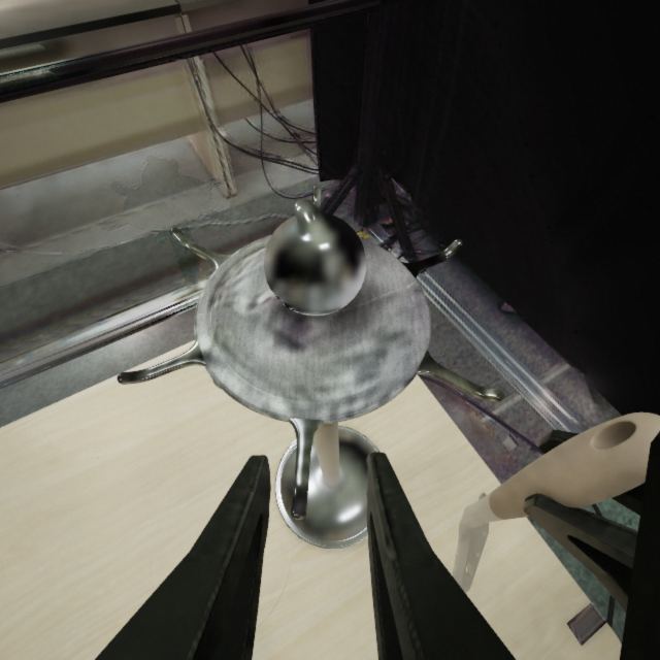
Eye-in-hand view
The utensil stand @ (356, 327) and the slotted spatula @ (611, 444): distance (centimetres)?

About 8.5 cm.

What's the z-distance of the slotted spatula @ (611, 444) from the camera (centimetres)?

About 10.8 cm.

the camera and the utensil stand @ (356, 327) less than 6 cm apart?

Nope.

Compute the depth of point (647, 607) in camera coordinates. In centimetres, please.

About 1.4 cm.

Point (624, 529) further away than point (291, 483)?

Nope.

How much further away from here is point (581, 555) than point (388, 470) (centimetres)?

About 3.7 cm.

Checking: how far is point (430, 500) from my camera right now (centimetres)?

About 45.4 cm.

